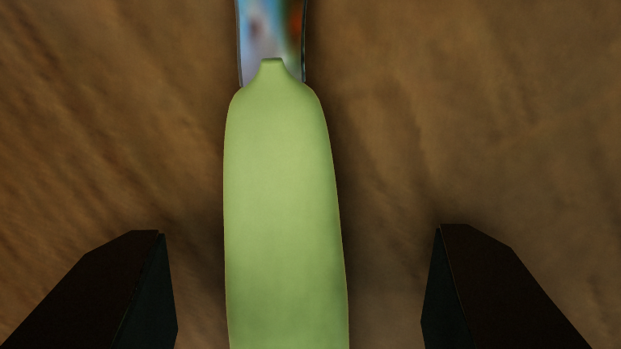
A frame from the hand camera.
Query: How far ahead along the tool axis is the spot at pixel (352,218) from the TCP, in centimeters? Reply in plain English.
Result: Looks like 0.7 centimetres.
Query: How far laterally do the gripper fingers have to travel to be aligned with the spot at pixel (352,218), in centimeters? Reply in plain English.
Result: Should be 1.0 centimetres right.
Query: Am I to the right of the spot at pixel (367,140), meaning I should slide left?
Result: no
Query: from the fingertips, is the spot at pixel (359,343) under 5 centimetres away
Result: yes
Query: What distance along the pointing axis separates the jaws from the spot at pixel (367,140), in centimeters? Reply in plain English.
Result: 0.8 centimetres more.
